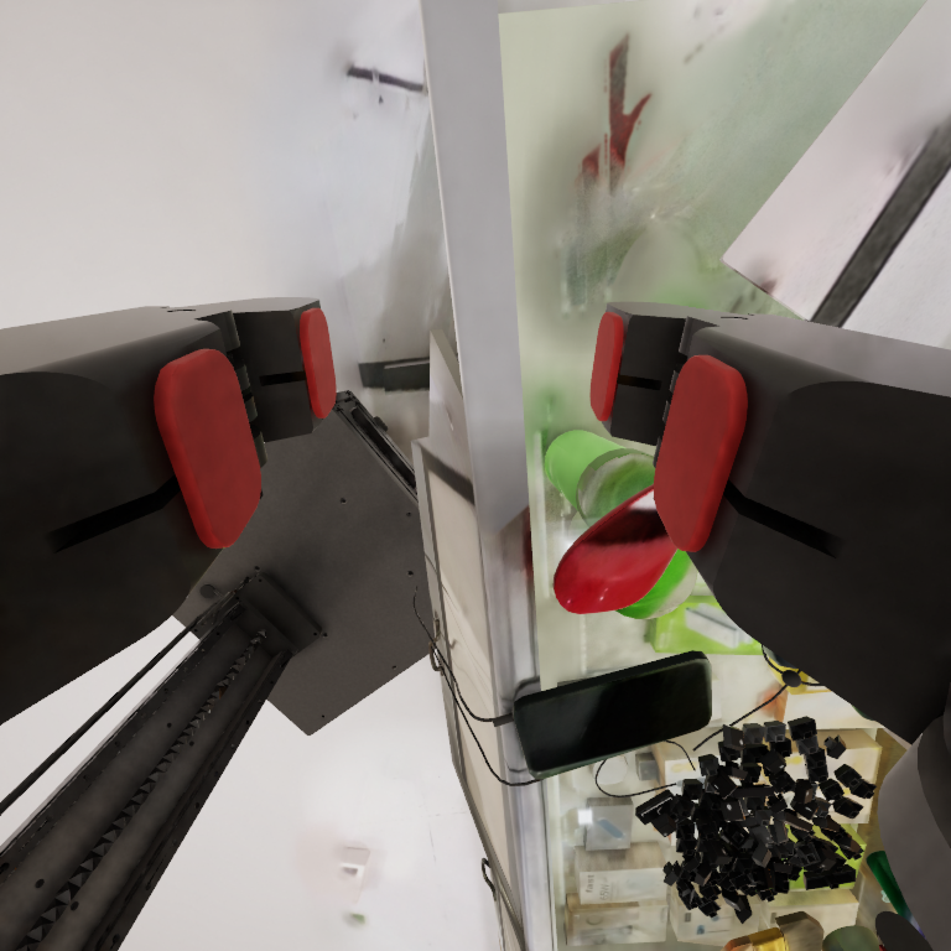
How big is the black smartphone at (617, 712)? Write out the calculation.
True span ~ 17.1 cm
Edges: (520, 741), (711, 686)
Span in pixels = sqrt((711 - 520)**2 + (741 - 686)**2) = 199 px
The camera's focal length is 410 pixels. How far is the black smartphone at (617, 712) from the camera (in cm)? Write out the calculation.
Distance from the camera = focal length * true span / span in pixels = 410 * 17.1 / 199 = 35.2 cm
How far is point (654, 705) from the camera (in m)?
0.356
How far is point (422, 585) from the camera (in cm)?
80.0
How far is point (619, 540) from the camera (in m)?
0.310
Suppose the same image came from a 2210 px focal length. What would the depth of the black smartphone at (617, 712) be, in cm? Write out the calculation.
Distance from the camera = focal length * true span / span in pixels = 2210 * 17.1 / 199 = 189.9 cm
